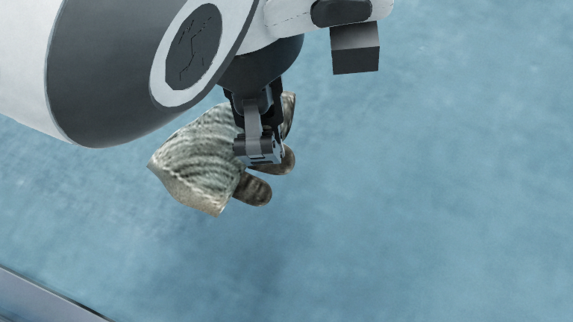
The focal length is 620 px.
Seen from the camera, pixel x=303, y=7 lies at a depth of 30.5 centimetres.
Comparing pixel x=295, y=16 and pixel x=172, y=32, the more distant object is pixel x=295, y=16.
The nearer to the camera, of pixel x=262, y=92 and pixel x=133, y=65, is pixel x=133, y=65.
The camera's distance to pixel x=157, y=80 comes out to 20.3 centimetres.
